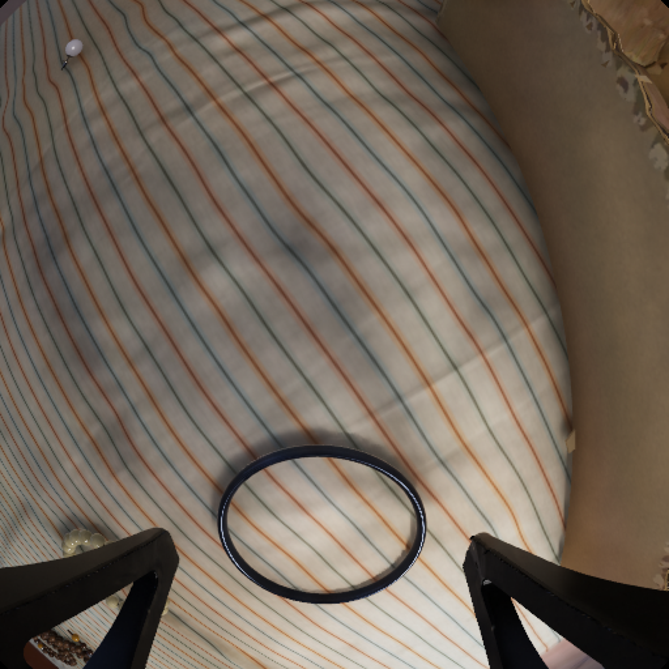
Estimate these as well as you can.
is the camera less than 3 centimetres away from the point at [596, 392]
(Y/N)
N
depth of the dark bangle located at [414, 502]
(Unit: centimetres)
That's 9 centimetres.
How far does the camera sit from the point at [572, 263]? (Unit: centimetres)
The depth is 7 centimetres.
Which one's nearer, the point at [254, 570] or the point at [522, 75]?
The point at [522, 75] is nearer the lens.
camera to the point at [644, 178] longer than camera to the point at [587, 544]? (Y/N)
N
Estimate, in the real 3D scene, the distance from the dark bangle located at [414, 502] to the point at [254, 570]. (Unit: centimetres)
About 6 centimetres.
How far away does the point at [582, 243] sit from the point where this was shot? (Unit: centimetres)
6 centimetres.
